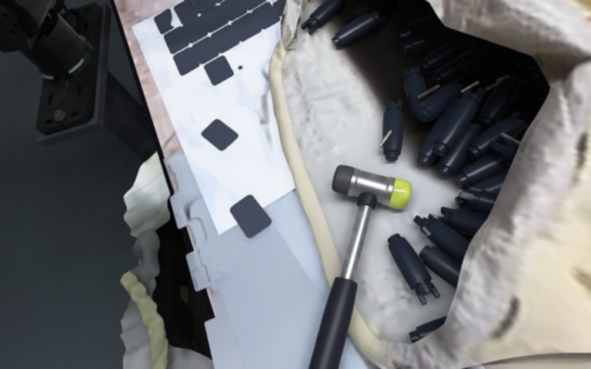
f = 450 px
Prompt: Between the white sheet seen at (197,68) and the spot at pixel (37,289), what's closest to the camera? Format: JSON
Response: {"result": "white sheet seen at (197,68)"}

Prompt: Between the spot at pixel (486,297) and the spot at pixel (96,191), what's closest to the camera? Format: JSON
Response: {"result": "spot at pixel (486,297)"}

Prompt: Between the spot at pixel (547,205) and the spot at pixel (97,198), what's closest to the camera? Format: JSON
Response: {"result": "spot at pixel (547,205)"}

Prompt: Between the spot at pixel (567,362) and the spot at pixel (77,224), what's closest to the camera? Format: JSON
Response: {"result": "spot at pixel (567,362)"}

